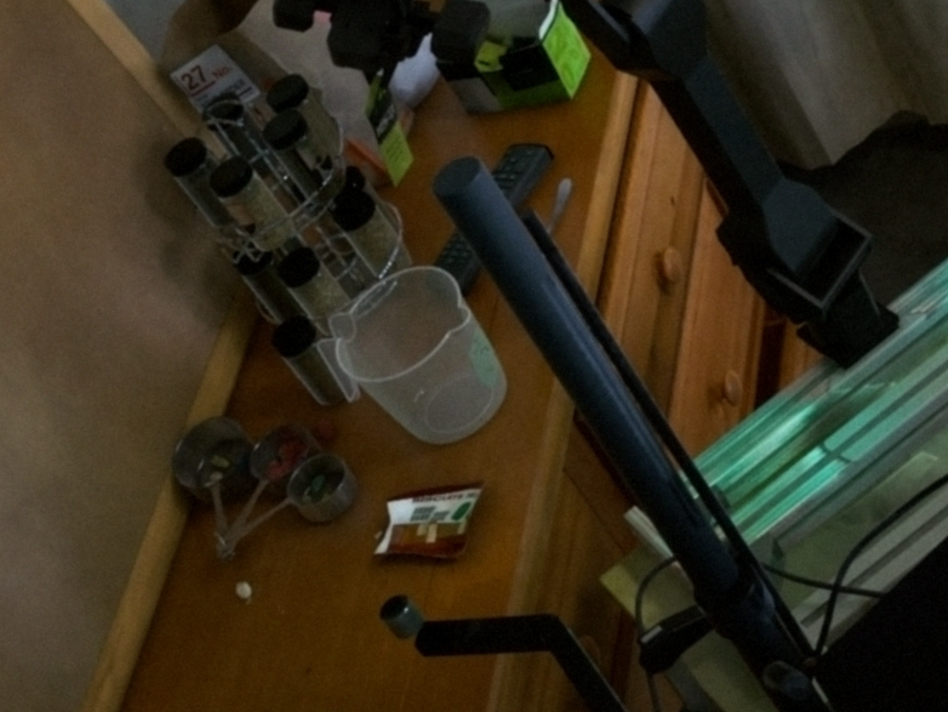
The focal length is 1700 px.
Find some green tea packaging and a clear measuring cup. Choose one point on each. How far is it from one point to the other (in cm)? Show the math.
Green tea packaging: at (394, 160), depth ≈ 158.9 cm
Clear measuring cup: at (426, 311), depth ≈ 158.8 cm
Gap in the image plane ≈ 14.4 cm
Depth gap = 158.9 − 158.8 = 0.1 cm
Distance = √(gap in the image plane² + depth gap²) = √(14.4² + 0.1²) = 14.4 cm
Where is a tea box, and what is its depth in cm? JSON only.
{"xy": [520, 78], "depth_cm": 179.7}
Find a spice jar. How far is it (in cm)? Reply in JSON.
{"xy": [303, 159], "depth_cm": 162.7}
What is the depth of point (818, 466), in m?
1.411
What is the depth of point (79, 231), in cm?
166.0
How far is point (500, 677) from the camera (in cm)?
135.9
